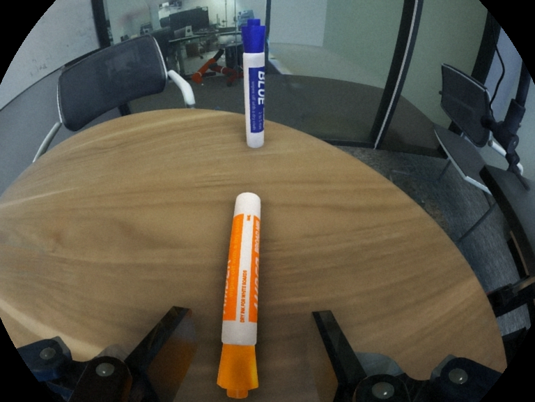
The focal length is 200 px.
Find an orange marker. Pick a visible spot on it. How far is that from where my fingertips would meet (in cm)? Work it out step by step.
Where the fingertips would meet: pixel (251, 329), depth ≈ 6.9 cm
Orange marker: pixel (248, 216), depth ≈ 12.0 cm
Forward = object depth - fingertip depth = 12.0 - 6.9 = 5.1 cm
Right of the fingertips ≈ -0.5 cm
Down from the fingertips ≈ -4.3 cm
Straight-line distance = √(forward² + right² + down²) = √(5.1² + (-0.5)² + (-4.3)²) = 6.7 cm
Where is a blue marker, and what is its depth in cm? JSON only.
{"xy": [251, 102], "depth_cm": 15.6}
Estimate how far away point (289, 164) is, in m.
0.179
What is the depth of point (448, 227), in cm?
96.6
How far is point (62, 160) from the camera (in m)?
0.198
